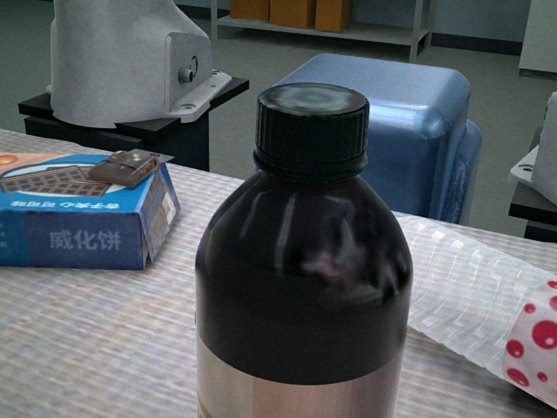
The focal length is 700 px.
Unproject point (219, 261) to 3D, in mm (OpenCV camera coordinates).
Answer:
(-16, 14, 189)

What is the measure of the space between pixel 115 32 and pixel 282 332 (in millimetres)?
540

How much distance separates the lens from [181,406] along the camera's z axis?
347 mm

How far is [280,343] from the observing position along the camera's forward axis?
183 mm

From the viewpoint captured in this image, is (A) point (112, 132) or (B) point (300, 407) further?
(A) point (112, 132)

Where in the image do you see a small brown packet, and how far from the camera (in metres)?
[143,162], 0.483 metres

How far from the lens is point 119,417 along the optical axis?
0.338 m

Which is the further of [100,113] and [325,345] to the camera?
[100,113]

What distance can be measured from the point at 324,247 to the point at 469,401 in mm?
217

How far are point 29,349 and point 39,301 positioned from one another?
4.7 cm

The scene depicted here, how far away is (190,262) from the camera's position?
471mm

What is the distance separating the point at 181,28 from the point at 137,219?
0.339 m

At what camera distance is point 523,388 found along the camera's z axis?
350 mm

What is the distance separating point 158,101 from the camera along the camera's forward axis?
0.693 meters

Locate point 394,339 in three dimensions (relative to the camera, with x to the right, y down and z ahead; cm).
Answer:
(3.3, 3.7, 19.7)

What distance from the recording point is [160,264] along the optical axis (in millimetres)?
467

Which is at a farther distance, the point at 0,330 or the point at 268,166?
the point at 0,330

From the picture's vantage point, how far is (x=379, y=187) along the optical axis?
72.2 cm
